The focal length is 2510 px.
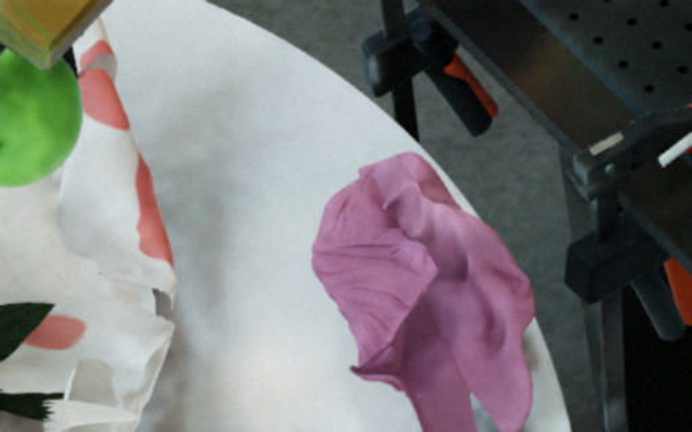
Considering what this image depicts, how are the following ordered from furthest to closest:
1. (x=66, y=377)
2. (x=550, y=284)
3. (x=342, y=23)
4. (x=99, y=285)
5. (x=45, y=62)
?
(x=342, y=23) → (x=550, y=284) → (x=99, y=285) → (x=66, y=377) → (x=45, y=62)

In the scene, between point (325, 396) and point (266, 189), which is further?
point (266, 189)

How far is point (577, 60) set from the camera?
1532mm

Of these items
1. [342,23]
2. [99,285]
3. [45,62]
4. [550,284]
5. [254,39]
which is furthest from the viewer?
[342,23]

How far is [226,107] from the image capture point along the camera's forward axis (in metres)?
1.590

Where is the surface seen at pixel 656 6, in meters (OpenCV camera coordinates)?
(0.190, -0.129, 1.538)

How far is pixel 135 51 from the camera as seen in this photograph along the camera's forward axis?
1630 millimetres

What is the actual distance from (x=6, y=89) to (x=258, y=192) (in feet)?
1.033

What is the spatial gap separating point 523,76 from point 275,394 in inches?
10.06

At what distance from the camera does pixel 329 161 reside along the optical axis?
155.2cm

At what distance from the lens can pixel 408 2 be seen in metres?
2.671

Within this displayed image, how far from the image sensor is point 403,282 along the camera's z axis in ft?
4.566

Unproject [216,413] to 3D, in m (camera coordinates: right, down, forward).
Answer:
(-0.074, 0.114, 1.437)

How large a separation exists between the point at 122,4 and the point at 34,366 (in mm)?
352

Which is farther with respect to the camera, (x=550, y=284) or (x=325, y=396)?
(x=550, y=284)

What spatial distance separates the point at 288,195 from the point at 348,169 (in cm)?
4.1

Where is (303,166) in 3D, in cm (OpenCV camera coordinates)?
(-2.6, -3.1, 155.1)

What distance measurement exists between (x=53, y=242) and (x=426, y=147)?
1.043 metres

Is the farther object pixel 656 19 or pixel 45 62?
pixel 656 19

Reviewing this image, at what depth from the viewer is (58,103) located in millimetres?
1264

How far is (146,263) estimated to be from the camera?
1462 millimetres

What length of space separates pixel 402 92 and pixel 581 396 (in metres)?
0.722

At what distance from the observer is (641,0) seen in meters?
1.542
